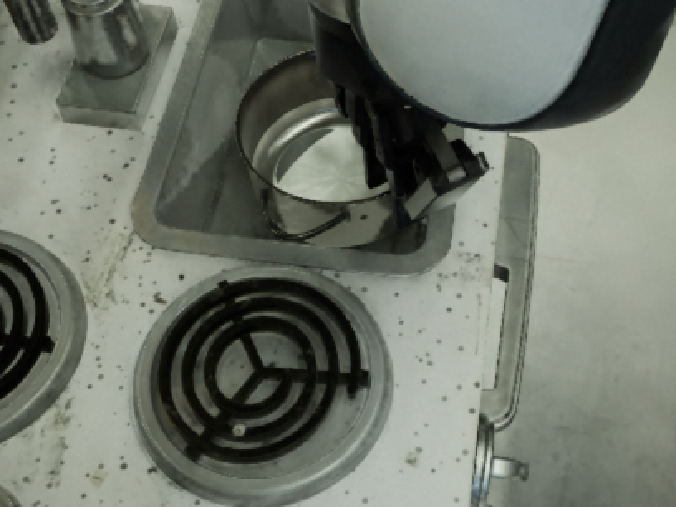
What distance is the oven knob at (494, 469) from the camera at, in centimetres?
50.9
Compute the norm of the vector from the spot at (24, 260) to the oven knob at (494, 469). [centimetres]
28.4
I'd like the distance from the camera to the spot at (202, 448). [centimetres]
46.9
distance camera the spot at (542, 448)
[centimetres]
106.7
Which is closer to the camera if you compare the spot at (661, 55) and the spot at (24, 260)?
spot at (24, 260)
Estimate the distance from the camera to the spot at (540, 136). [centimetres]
130.0
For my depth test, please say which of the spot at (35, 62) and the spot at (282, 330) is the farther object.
spot at (35, 62)
